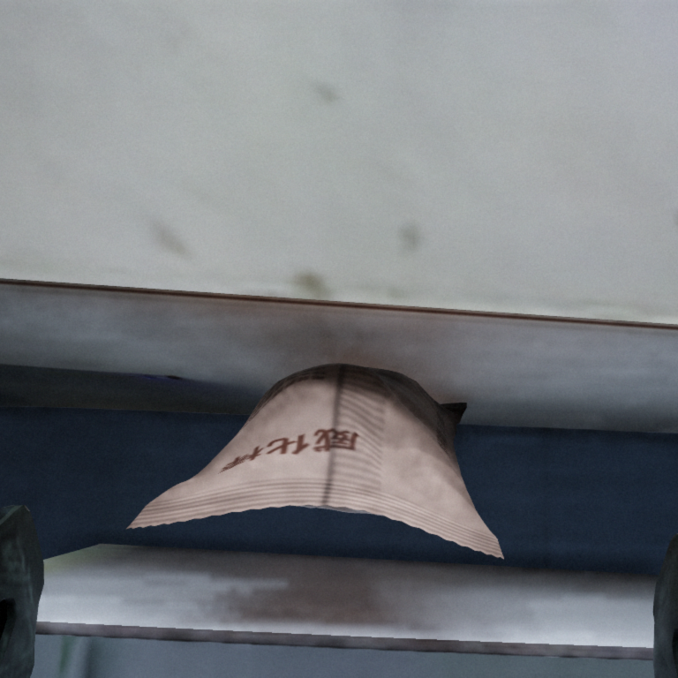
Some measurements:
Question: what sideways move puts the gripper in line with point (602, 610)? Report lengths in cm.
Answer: Right 5.5 centimeters

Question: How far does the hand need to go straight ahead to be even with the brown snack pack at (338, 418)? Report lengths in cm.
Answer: ~3.8 centimeters

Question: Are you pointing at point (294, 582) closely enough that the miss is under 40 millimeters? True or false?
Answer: False

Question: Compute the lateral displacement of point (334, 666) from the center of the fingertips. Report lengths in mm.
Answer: Left 11 millimeters

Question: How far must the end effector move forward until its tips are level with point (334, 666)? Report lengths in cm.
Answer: ~8.1 centimeters

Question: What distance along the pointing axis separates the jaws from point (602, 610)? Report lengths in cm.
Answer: ~4.1 centimeters

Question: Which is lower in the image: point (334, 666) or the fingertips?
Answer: Point (334, 666)

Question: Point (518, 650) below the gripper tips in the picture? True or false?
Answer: True

